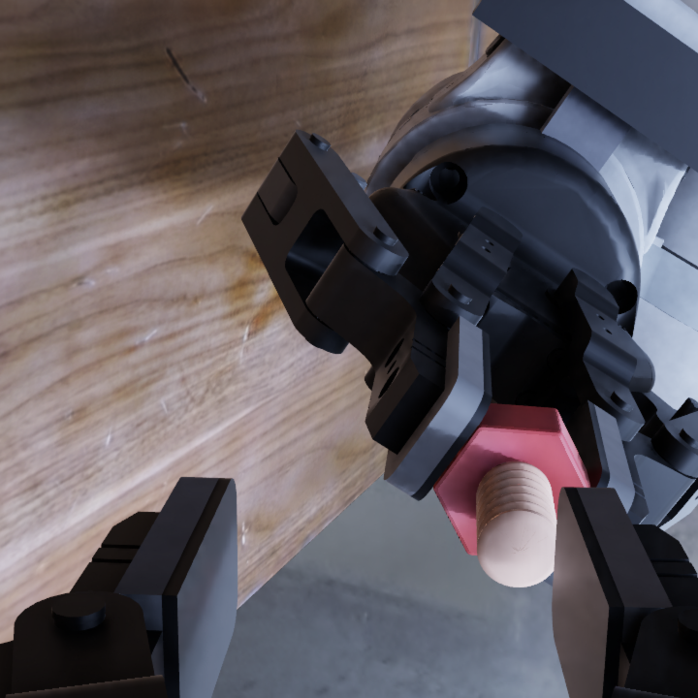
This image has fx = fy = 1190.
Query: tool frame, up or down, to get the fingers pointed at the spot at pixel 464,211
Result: up
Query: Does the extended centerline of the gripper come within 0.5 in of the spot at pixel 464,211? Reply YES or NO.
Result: NO
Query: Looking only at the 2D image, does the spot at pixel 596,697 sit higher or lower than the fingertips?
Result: lower
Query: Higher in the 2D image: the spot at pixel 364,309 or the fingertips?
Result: the spot at pixel 364,309
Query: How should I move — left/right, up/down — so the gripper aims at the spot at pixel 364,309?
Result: left: 0.3 in / up: 0.6 in
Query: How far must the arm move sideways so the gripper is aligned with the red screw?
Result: right: 0.5 in
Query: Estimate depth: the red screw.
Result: ~7.1 in
